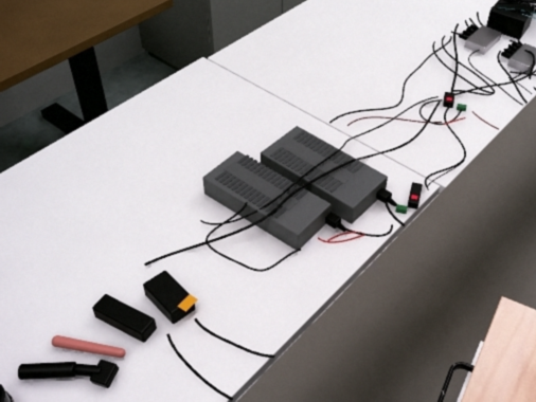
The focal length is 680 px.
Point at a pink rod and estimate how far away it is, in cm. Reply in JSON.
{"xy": [103, 350], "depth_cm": 108.8}
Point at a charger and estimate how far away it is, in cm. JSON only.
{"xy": [245, 184], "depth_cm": 132.2}
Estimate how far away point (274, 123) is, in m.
1.537
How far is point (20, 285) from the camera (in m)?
1.185
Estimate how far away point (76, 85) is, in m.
2.300
